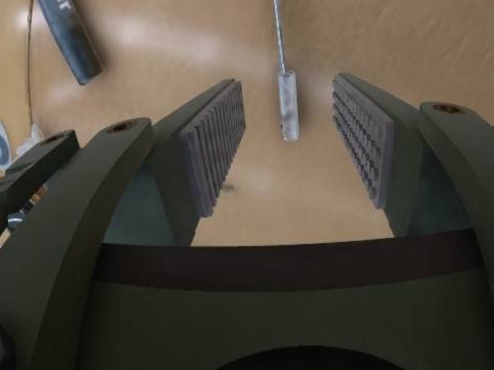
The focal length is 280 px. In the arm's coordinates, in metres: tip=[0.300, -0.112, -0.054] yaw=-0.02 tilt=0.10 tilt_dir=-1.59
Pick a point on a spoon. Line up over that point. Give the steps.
Spoon: pixel (287, 101)
Going straight down, the gripper lands at: (287, 86)
Error right in the image ≈ -0.001 m
Error up in the image ≈ -0.009 m
Image right, in the arm's axes = (cos(yaw), sin(yaw)) = (cos(-0.02), sin(-0.02)) = (1.000, -0.020)
Image up, in the arm's axes = (-sin(yaw), cos(yaw)) = (0.020, 1.000)
Move = error right × image right + error up × image up = -0.001 × (1.000, -0.020) + (-0.009) × (0.020, 1.000) = (-0.001, -0.009) m
New position = tip + move = (0.300, -0.112) + (-0.001, -0.009) = (0.299, -0.121) m
Length of the move = √((-0.001)² + (-0.009)²) = 0.009 m
Lined up to begin with (within 0.02 m)? 0.009 < 0.02, so yes
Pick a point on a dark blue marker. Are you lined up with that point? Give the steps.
Dark blue marker: pixel (65, 18)
Going straight down, the gripper lands at: (287, 86)
Error right in the image ≈ -0.123 m
Error up in the image ≈ 0.061 m
Image right, in the arm's axes = (cos(yaw), sin(yaw)) = (cos(-0.02), sin(-0.02)) = (1.000, -0.020)
Image up, in the arm's axes = (-sin(yaw), cos(yaw)) = (0.020, 1.000)
Move = error right × image right + error up × image up = -0.123 × (1.000, -0.020) + 0.061 × (0.020, 1.000) = (-0.122, 0.063) m
New position = tip + move = (0.300, -0.112) + (-0.122, 0.063) = (0.178, -0.049) m
Length of the move = √((-0.122)² + 0.063²) = 0.137 m
Lined up (within 0.02 m)? 0.137 ≥ 0.02, so no
